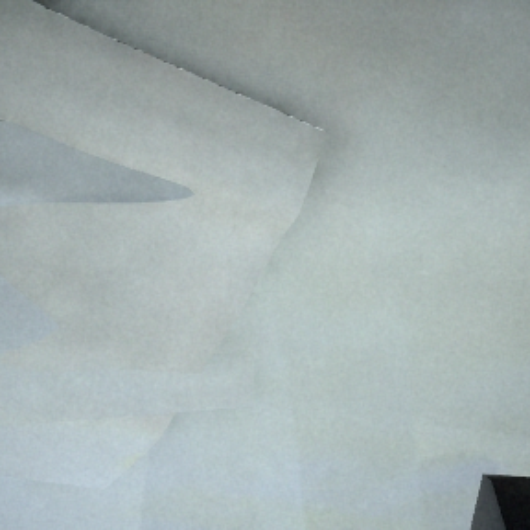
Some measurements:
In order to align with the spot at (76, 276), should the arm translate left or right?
left
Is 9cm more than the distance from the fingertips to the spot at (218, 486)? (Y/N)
N.
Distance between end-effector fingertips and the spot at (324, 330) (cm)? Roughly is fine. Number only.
7
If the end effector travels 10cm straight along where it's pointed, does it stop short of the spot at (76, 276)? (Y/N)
N.
